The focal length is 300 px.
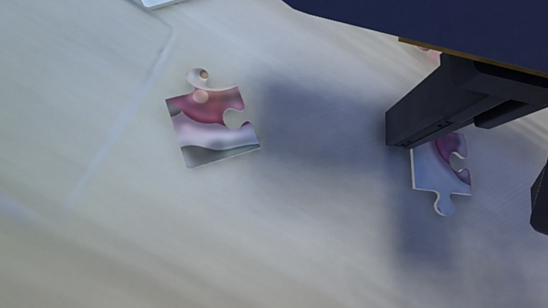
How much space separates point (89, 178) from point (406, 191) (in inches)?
4.99

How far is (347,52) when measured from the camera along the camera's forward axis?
0.483ft

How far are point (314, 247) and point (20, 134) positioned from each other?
11.4 centimetres

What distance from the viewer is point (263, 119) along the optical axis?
0.418ft

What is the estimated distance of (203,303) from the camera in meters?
0.10

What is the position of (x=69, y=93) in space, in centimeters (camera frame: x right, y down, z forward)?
(-7.6, -2.2, 11.4)

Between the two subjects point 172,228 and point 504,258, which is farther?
point 504,258

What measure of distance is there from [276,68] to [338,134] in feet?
0.13

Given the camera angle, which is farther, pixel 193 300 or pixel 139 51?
pixel 139 51

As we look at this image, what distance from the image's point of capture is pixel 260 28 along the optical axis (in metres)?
0.14

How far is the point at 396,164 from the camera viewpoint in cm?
13.5

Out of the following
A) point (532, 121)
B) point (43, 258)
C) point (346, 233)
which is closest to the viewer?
point (43, 258)

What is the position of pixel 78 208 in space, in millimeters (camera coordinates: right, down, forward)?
(-67, 19, 103)

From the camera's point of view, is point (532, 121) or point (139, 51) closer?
point (139, 51)

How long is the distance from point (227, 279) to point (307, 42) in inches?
4.31

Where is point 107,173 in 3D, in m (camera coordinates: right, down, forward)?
(-0.060, 0.007, 0.108)

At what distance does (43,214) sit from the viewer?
3.96 inches

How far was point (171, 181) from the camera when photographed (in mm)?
112

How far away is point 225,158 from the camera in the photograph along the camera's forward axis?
4.66 inches

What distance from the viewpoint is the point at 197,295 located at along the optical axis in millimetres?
103

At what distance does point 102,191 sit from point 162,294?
0.04m

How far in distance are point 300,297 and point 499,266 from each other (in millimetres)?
93

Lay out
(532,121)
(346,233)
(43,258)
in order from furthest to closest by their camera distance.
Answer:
(532,121), (346,233), (43,258)
